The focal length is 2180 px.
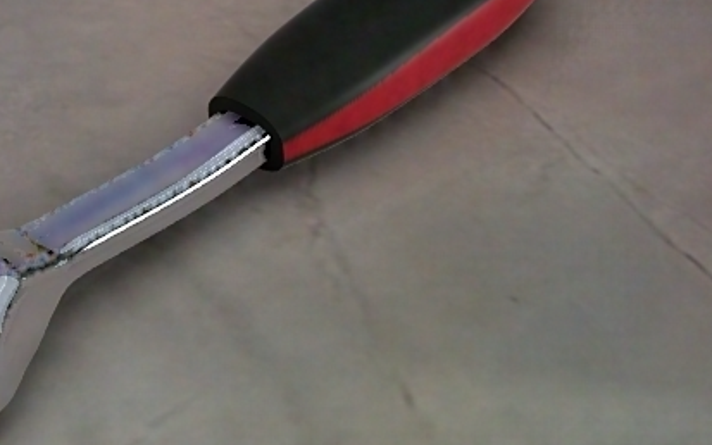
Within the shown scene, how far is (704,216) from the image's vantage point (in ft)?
0.997

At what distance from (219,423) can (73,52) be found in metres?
0.085

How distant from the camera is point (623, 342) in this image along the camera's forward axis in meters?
0.283

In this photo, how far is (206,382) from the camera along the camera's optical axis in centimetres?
27.7

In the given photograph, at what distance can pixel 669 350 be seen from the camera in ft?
0.926

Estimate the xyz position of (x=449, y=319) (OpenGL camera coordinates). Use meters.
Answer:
(0.012, -0.013, -0.287)

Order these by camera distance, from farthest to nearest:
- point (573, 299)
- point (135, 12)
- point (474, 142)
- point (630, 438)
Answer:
point (135, 12)
point (474, 142)
point (573, 299)
point (630, 438)

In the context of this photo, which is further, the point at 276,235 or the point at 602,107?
the point at 602,107

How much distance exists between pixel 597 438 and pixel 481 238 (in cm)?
4.1

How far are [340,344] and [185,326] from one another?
21 mm

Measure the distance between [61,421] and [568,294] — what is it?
0.228ft

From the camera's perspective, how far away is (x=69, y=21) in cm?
34.1

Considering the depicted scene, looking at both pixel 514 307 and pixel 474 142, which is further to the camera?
pixel 474 142

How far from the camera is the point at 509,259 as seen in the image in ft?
0.972

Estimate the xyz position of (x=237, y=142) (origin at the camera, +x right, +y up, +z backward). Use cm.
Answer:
(-1.6, 1.1, -30.1)

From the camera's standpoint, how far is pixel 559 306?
289 mm

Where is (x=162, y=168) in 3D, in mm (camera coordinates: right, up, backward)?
(-26, 7, -296)

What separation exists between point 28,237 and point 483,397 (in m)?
0.062

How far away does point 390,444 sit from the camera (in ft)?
0.881

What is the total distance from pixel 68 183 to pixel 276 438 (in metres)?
0.060

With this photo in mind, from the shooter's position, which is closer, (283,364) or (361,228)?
(283,364)

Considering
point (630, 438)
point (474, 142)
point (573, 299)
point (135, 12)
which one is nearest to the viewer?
point (630, 438)

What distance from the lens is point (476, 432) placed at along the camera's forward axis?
27.0 centimetres
